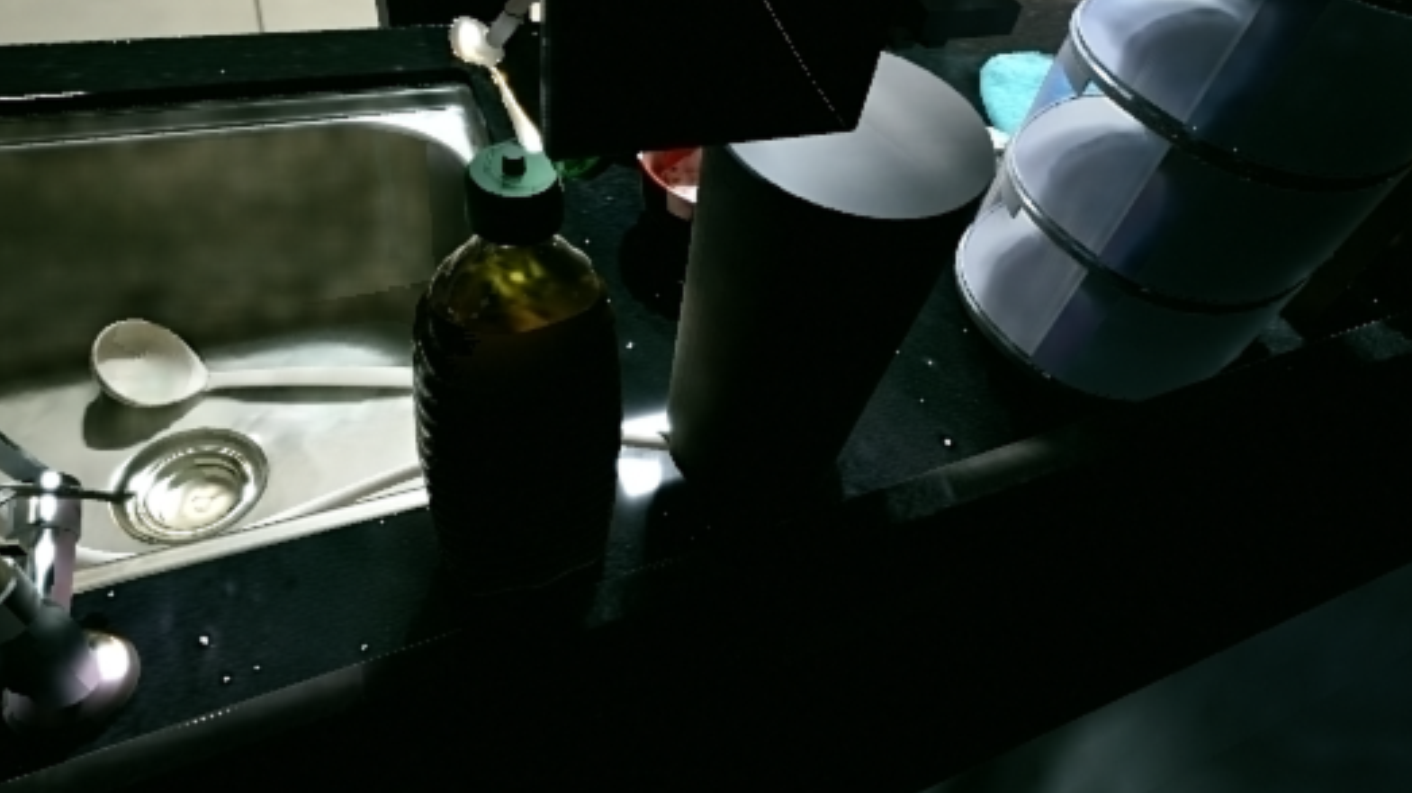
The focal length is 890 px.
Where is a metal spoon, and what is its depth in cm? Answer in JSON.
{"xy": [465, 36], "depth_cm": 78.9}
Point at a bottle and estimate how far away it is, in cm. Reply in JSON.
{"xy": [492, 384], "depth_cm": 33.7}
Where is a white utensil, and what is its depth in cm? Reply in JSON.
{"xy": [163, 373], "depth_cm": 76.9}
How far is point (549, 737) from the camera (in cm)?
39.6
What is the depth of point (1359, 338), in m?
0.681
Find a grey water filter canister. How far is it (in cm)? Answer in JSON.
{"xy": [751, 408], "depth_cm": 46.0}
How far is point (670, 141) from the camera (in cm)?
22.0
